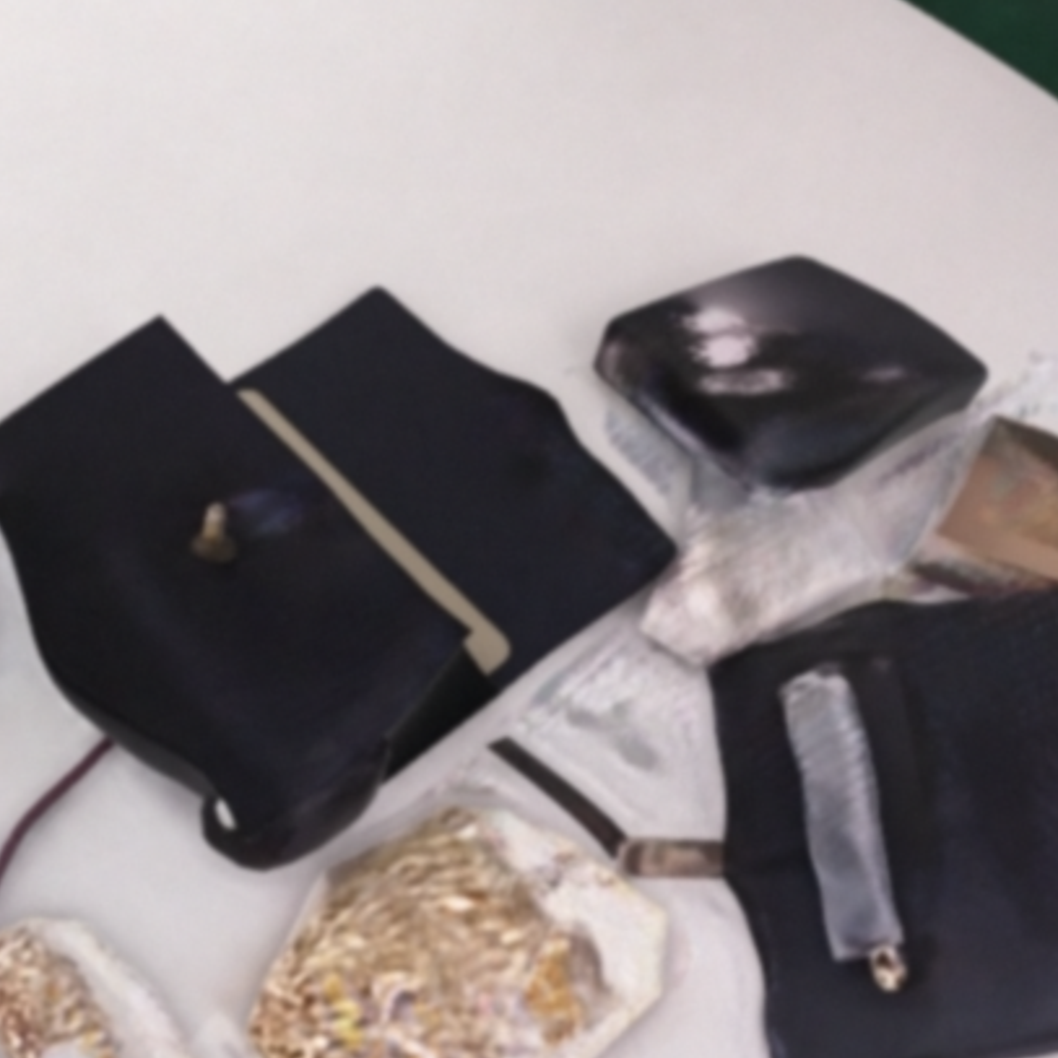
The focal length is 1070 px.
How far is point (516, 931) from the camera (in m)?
0.468
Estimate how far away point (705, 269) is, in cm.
73.4
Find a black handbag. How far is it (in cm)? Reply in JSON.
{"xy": [250, 549], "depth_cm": 45.8}
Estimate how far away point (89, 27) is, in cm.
74.0
